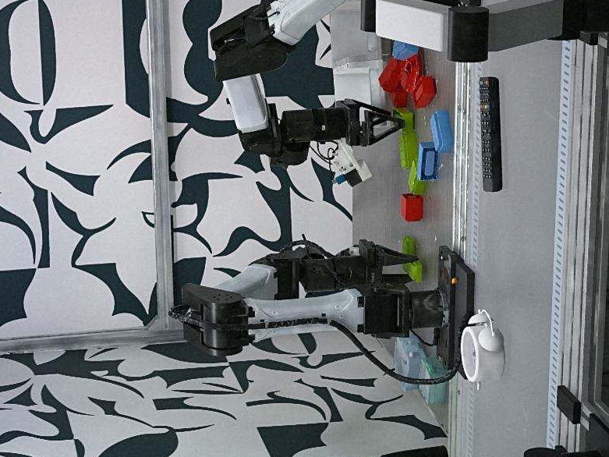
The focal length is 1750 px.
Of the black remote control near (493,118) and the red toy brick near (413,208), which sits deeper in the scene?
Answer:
The red toy brick.
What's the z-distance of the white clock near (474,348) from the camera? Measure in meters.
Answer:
Around 2.67 meters.
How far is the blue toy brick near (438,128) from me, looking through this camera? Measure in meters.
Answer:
Around 2.88 meters.
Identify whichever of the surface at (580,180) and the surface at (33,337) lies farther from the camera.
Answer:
The surface at (33,337).
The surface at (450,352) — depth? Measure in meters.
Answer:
Around 2.88 meters.
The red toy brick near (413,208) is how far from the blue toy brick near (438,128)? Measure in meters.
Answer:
Around 0.24 meters.
